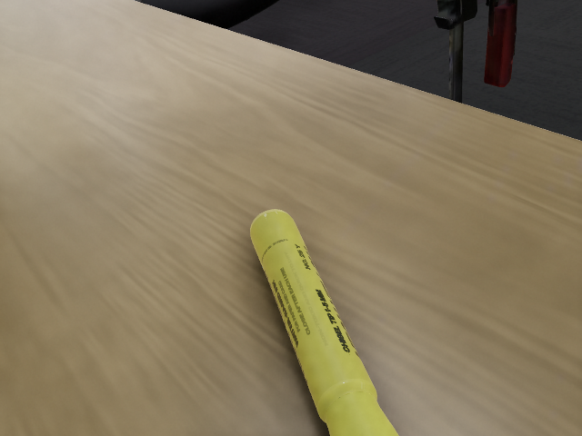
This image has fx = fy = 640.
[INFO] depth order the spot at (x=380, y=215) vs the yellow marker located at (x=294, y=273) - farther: The spot at (x=380, y=215).
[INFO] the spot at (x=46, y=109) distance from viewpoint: 40.8 cm.
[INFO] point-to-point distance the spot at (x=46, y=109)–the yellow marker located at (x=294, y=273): 26.7 cm.
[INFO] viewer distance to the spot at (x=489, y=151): 28.6 cm.
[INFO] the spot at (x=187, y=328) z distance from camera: 22.2 cm.
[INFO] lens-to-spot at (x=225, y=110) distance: 36.5 cm.
